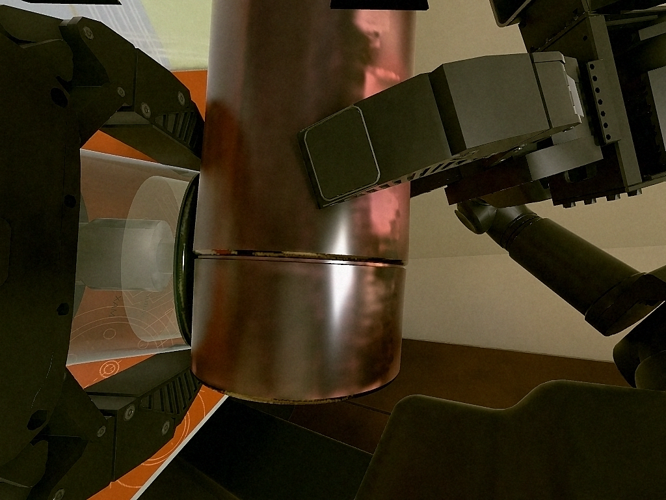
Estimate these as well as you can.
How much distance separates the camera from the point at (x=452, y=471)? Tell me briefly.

About 272mm.

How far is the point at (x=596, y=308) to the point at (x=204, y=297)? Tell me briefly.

~469mm

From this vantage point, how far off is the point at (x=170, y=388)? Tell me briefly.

Its depth is about 127mm.

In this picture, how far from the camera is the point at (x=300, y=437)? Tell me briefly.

About 566mm from the camera.

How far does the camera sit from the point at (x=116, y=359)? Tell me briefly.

270mm.

